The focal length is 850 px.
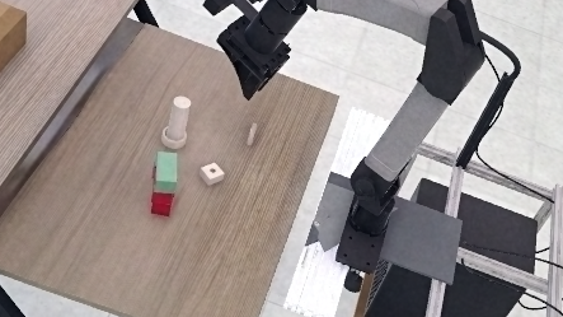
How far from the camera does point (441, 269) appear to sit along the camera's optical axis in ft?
4.704

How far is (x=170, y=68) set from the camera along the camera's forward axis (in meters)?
1.615

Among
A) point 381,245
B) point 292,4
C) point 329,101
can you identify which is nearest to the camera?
point 292,4

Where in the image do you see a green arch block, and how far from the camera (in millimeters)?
(165, 171), 1315 millimeters

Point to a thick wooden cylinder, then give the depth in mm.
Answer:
[183,108], 1415 mm

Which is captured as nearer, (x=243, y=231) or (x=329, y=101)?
(x=243, y=231)

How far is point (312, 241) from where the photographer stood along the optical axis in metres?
1.411

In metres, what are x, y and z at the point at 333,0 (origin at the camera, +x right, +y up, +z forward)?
(0.075, 0.226, 1.207)

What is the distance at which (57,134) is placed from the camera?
56.74 inches

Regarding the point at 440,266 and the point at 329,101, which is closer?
the point at 440,266

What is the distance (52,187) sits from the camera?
135.8 cm

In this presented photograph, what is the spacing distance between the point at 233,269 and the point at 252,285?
0.133 feet

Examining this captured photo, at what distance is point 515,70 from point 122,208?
70.7 cm

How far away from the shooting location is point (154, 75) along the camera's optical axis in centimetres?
159.0

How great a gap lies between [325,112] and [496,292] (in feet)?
1.550

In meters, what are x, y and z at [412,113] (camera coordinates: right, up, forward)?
(0.194, 0.066, 1.245)

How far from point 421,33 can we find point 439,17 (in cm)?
4.7

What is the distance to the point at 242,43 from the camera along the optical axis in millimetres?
1336

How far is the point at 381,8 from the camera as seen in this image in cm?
117.6
